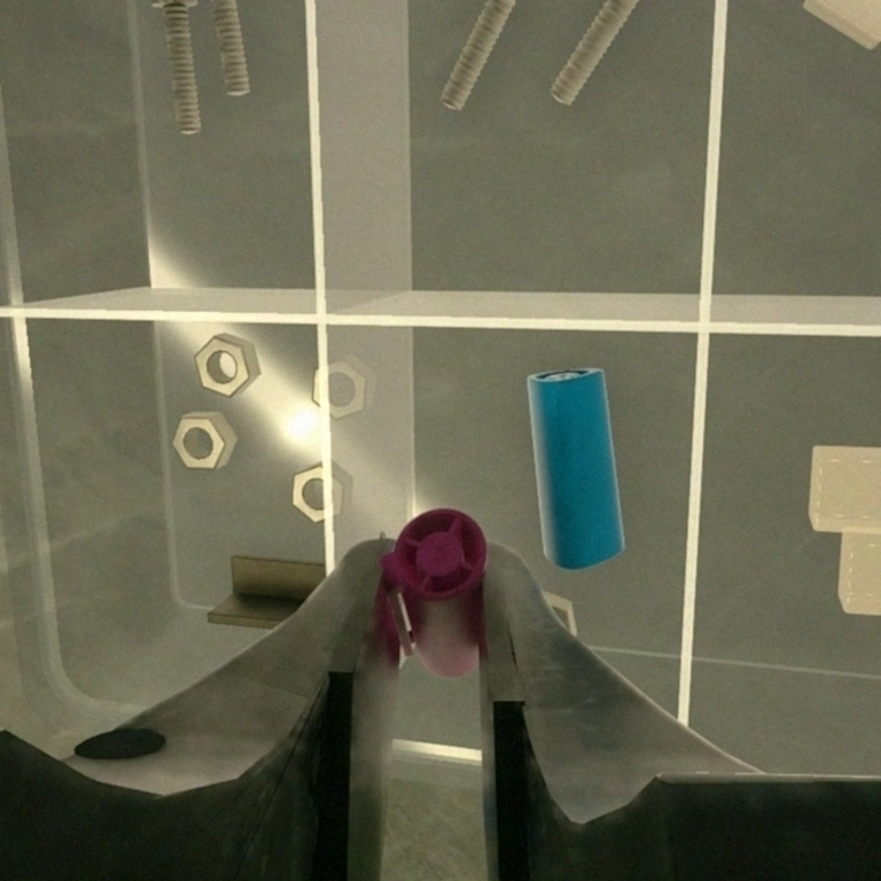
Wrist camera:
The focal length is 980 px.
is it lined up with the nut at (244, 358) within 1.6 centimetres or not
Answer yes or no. No
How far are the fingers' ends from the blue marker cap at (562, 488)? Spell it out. Two centimetres
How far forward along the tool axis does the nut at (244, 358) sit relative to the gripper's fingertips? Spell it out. Four centimetres
